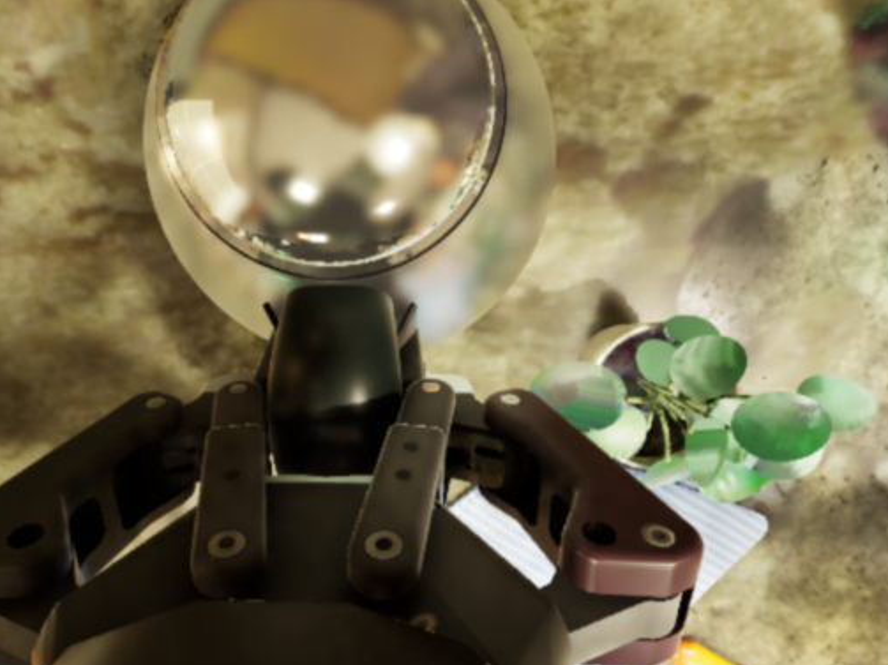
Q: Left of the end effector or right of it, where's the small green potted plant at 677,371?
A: Right.
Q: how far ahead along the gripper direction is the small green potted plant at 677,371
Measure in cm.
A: Around 5.3 centimeters.
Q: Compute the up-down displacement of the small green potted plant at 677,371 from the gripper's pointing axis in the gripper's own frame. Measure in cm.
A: 3.7 centimeters down.
